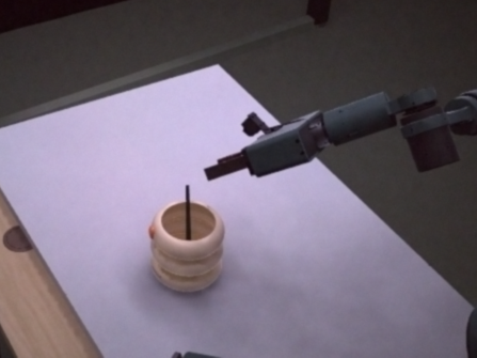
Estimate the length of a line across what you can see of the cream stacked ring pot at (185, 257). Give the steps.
Actual size ≈ 10.4 cm
Edge pixels: (150, 245), (223, 245)
Size in the image = 223 - 150 = 73 px
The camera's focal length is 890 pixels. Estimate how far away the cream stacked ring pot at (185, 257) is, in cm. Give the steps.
Depth = focal length · actual size / size in the image = 890 · 10.4 / 73 = 126.8 cm
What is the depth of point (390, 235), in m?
1.378
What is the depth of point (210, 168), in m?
1.215
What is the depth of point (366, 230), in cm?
138.7
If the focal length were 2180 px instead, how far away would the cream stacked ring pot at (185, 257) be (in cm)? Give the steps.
Depth = focal length · actual size / size in the image = 2180 · 10.4 / 73 = 310.6 cm
